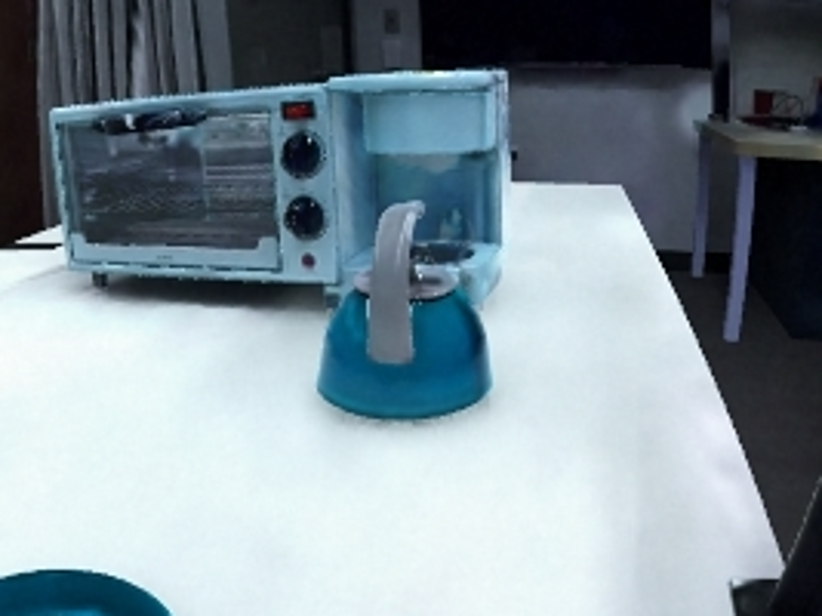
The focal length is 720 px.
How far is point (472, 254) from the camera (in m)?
0.645
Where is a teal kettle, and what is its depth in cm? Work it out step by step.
Pixel: (358, 349)
Edges: (320, 361), (461, 291)
Apparent size = √((461 - 320)² + (361 - 291)²) = 157 px
Actual size ≈ 10.5 cm
Depth = focal length · actual size / apparent size = 720 · 10.5 / 157 = 48.2 cm
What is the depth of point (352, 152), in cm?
64.7
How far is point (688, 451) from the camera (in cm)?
37.6
